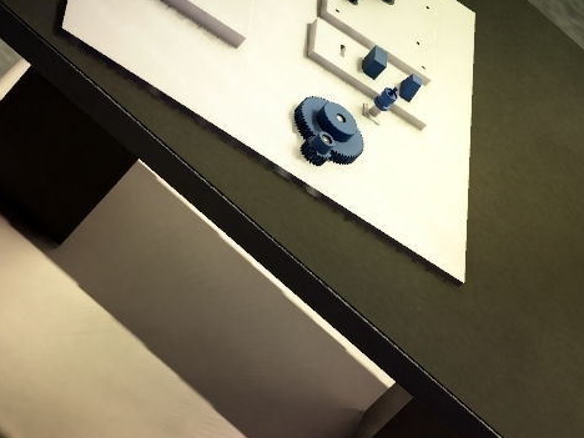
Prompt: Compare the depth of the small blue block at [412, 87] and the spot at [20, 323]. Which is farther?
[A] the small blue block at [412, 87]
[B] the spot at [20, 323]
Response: B

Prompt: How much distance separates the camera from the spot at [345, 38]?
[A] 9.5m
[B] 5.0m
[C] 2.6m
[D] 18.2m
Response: C

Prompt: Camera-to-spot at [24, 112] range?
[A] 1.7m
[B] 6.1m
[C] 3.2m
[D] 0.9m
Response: C

